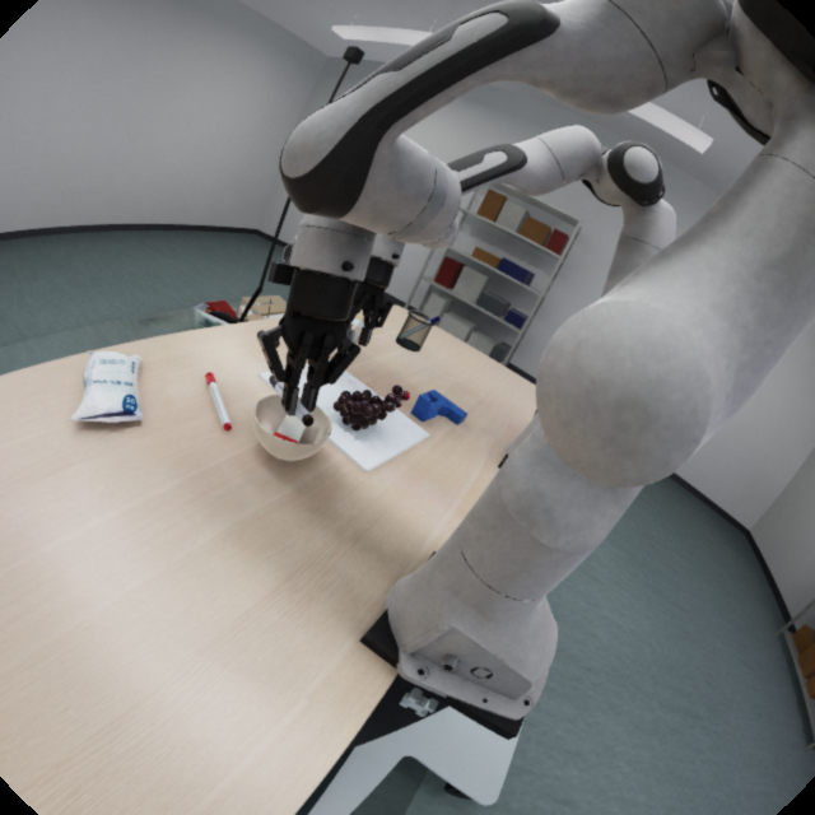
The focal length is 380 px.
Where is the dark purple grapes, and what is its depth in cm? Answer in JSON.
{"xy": [369, 406], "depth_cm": 61.7}
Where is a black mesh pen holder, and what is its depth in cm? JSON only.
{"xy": [413, 329], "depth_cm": 109.7}
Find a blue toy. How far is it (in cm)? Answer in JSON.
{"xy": [427, 411], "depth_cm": 78.1}
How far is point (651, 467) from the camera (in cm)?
14.8
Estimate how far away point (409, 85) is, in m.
0.19
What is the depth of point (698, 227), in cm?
17.2
